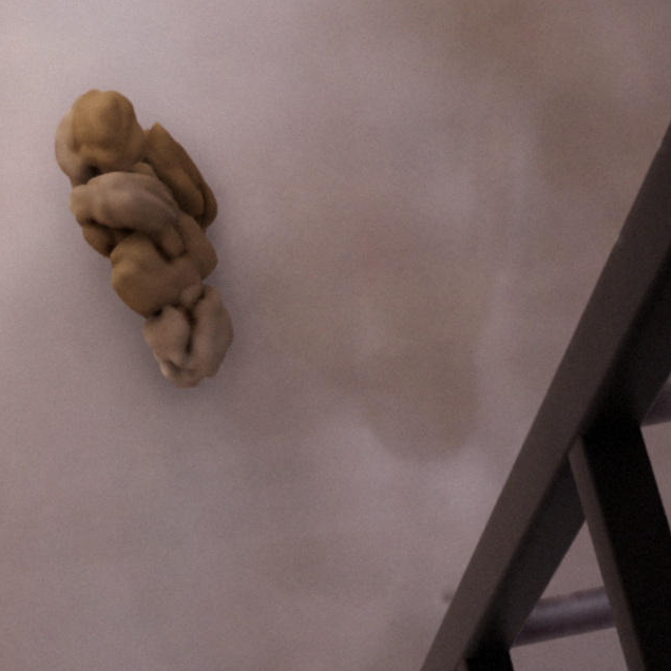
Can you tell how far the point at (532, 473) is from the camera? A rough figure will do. 17 in from the camera.
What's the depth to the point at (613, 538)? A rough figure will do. It's roughly 16 in from the lens.
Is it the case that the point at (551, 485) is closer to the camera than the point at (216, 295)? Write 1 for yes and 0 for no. 1
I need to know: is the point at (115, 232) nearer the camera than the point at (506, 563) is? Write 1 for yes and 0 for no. 0
